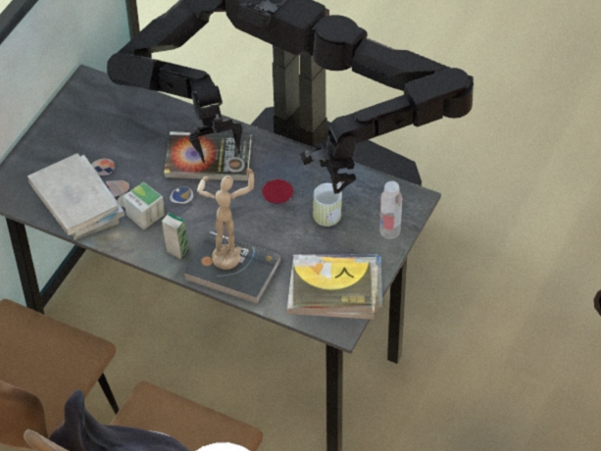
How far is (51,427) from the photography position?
4648 mm

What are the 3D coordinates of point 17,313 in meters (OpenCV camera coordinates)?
(-0.822, 0.255, 4.896)

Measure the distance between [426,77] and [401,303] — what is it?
85.3cm

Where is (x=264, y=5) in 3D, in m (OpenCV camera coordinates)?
(-0.099, -0.602, 4.618)

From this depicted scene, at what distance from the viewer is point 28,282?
506.2 centimetres

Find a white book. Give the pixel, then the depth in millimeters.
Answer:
(76, 181), 4669 millimeters

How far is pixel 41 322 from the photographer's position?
4874mm

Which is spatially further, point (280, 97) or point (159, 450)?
point (280, 97)

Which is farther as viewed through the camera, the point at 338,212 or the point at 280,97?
the point at 280,97

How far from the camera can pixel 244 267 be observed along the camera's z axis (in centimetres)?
453.7

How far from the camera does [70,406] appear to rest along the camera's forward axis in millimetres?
4165

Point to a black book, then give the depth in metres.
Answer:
[239, 283], 4.501 metres

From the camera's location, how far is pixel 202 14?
472.5 centimetres

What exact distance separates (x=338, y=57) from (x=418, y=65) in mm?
223

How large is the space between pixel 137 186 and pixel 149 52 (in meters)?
0.465

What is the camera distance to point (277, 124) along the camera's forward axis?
515.2cm

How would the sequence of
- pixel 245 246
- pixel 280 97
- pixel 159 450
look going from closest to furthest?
pixel 159 450 → pixel 245 246 → pixel 280 97

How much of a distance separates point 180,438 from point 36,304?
31.40 inches

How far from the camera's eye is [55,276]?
5.425m
